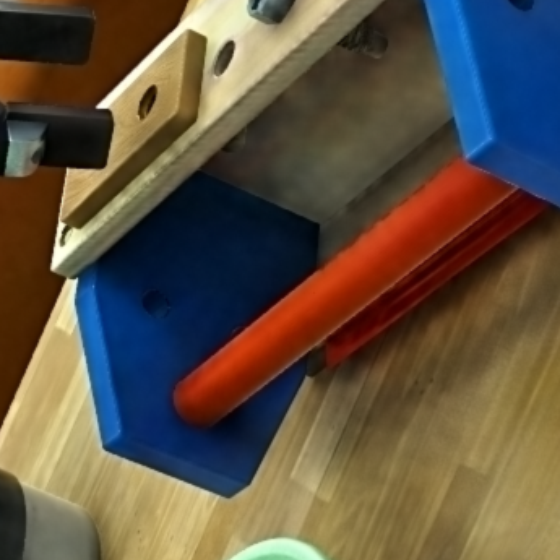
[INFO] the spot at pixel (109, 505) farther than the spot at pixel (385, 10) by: 22.5 centimetres
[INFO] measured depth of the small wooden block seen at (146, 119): 94.3 centimetres
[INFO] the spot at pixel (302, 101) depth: 100.1 centimetres
